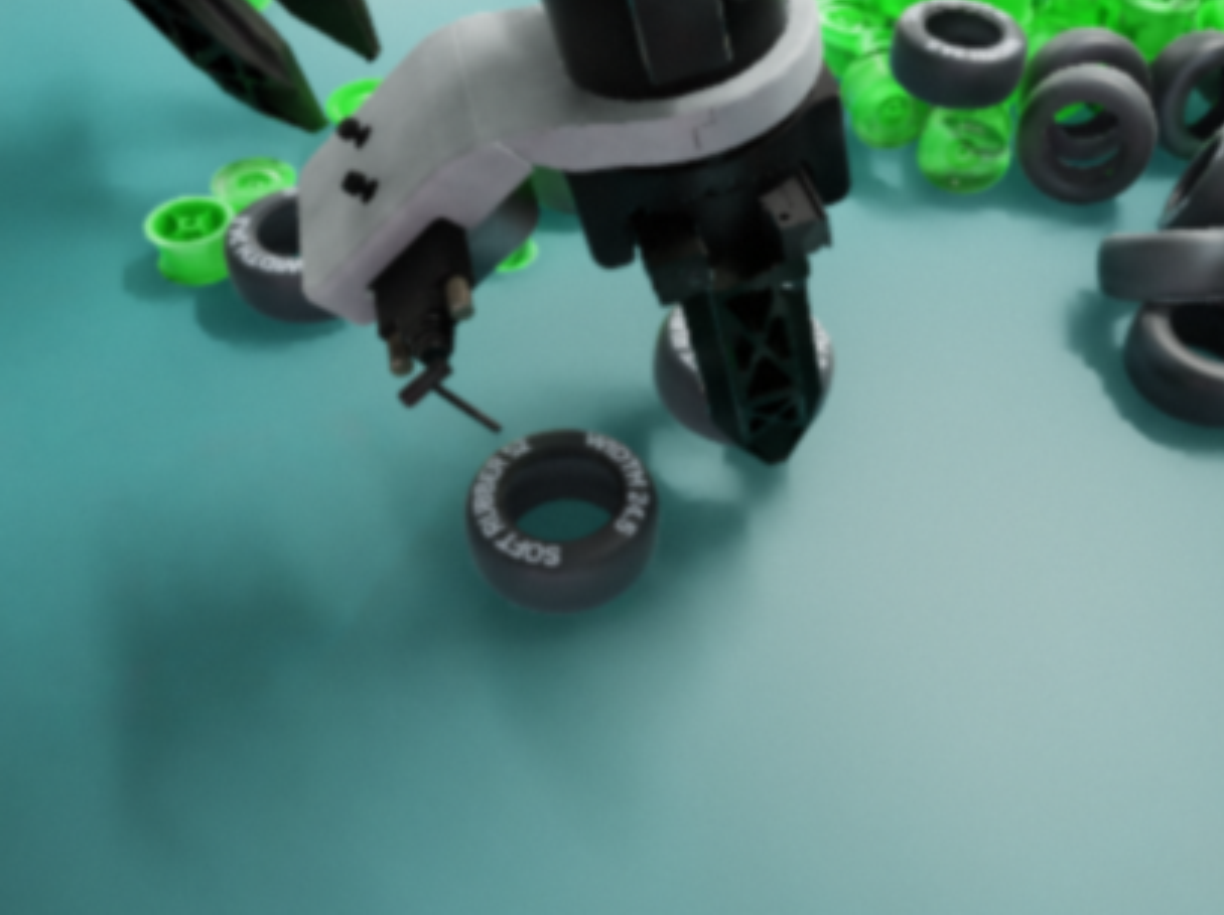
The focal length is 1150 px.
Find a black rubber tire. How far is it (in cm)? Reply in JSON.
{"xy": [557, 478], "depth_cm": 31.9}
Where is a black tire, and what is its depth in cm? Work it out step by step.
Pixel: (1171, 261)
Opposite edges: (1176, 230), (1180, 301)
Size in pixels = sqrt((1180 - 1176)^2 + (301 - 230)^2) = 71 px
True size: about 2.2 cm
Distance from the camera = focal length * true size / size in pixels = 1150 * 2.2 / 71 = 35.6 cm
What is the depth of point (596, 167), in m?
0.23
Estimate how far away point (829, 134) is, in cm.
24.9
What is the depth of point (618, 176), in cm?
23.9
